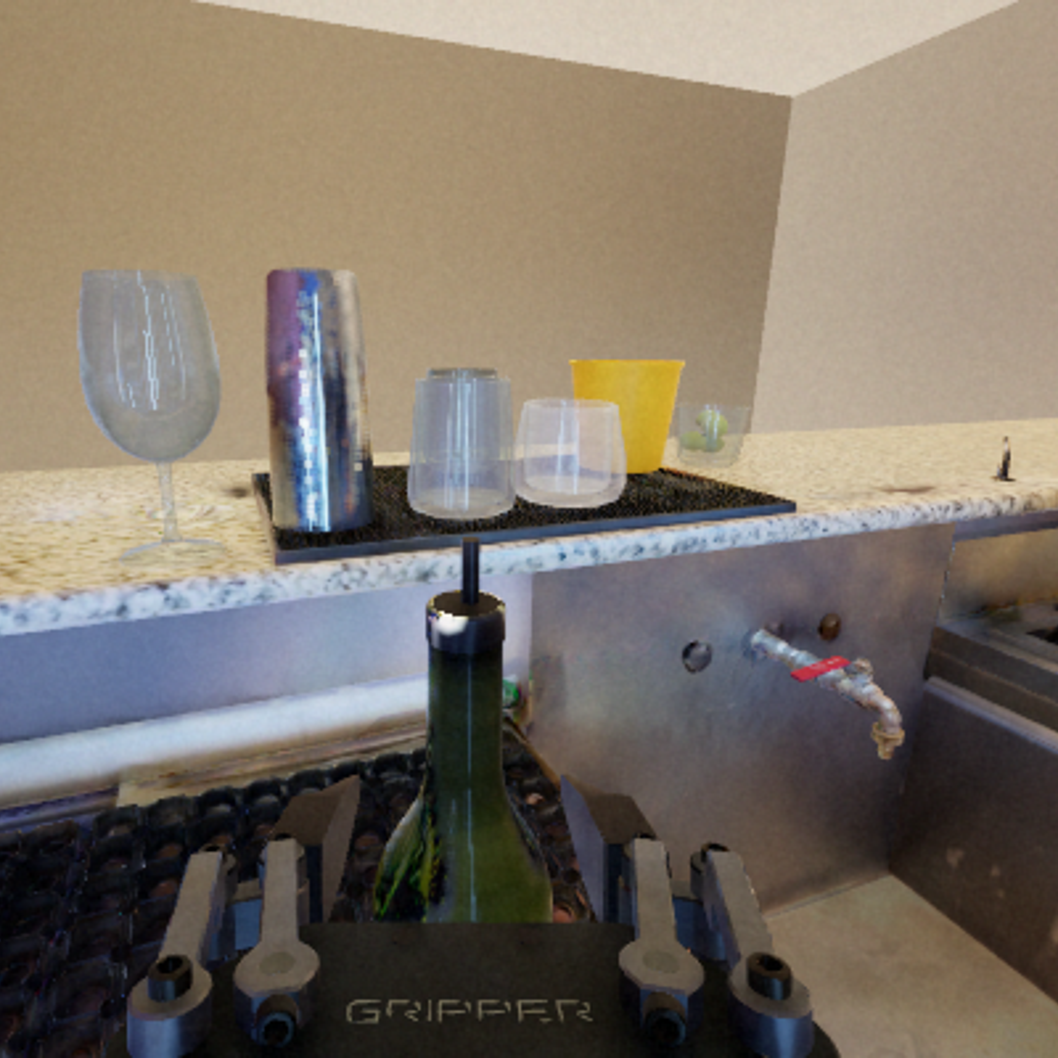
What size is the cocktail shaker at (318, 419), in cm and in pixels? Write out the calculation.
True size ≈ 18.0 cm
Edges: (313, 267), (323, 531)
Size in the image = sqrt((323 - 313)^2 + (531 - 267)^2) = 264 px
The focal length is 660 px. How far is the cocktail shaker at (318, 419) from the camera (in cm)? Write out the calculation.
Distance from the camera = focal length * true size / size in the image = 660 * 18.0 / 264 = 45.0 cm
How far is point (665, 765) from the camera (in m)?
0.783
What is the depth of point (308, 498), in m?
0.471
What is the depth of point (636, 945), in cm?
9.2
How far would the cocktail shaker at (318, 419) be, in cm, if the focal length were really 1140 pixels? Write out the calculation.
Distance from the camera = focal length * true size / size in the image = 1140 * 18.0 / 264 = 77.7 cm
